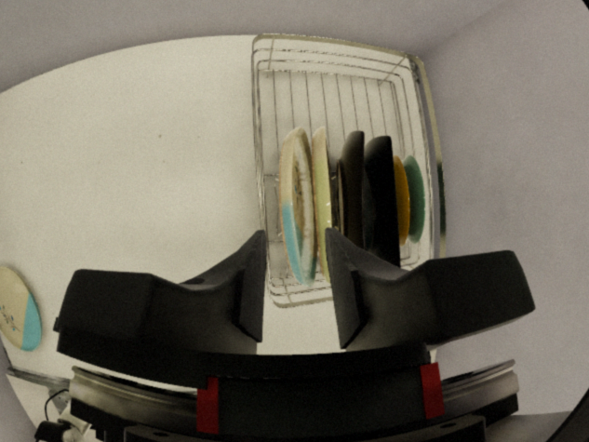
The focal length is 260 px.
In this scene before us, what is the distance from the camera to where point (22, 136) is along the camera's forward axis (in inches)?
12.41

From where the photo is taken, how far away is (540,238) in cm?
28.8

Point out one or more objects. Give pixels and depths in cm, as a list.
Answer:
- beige green plate (317, 153): 26.0 cm

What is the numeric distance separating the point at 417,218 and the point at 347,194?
14.3 cm

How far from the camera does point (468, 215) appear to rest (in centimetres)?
45.6

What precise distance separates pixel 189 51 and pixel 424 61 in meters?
0.542

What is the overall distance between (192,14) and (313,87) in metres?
0.270

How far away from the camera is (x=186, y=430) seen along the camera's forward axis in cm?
2.7

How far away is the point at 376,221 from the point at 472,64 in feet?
1.371

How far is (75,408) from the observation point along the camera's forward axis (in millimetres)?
26

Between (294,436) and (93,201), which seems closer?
(294,436)

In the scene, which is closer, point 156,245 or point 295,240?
point 295,240

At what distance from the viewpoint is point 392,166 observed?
267mm

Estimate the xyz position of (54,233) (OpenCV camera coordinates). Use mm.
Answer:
(-470, 23, 352)

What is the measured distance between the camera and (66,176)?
1.162ft

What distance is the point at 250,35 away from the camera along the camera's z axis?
16.41 inches

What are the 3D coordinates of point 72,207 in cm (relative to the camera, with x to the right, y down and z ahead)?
(-41.9, -2.7, 36.1)

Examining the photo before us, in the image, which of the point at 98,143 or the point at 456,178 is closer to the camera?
the point at 98,143
